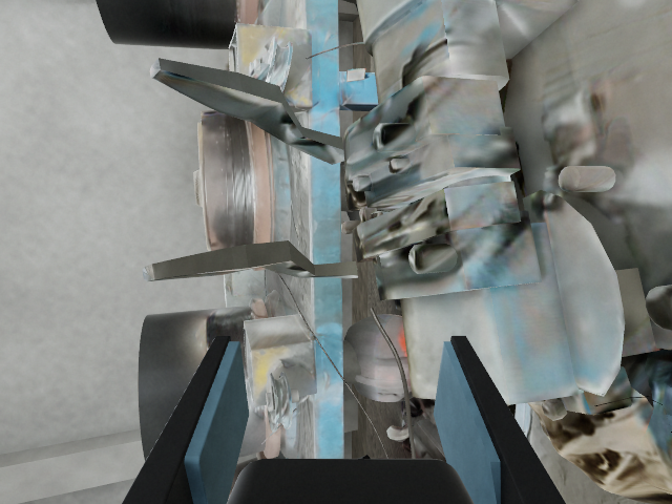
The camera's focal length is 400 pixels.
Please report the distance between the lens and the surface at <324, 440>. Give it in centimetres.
The camera is 121.6 centimetres from the surface at <324, 440>.

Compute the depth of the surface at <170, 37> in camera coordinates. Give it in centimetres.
The depth is 131.7 centimetres.

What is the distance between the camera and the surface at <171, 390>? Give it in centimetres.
Roughly 134.6 centimetres from the viewpoint.

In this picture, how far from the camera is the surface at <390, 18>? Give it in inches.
Around 9.9 inches.

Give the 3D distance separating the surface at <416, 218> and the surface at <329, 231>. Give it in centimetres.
Roughly 87.7 centimetres in a straight line.

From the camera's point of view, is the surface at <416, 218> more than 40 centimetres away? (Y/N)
N

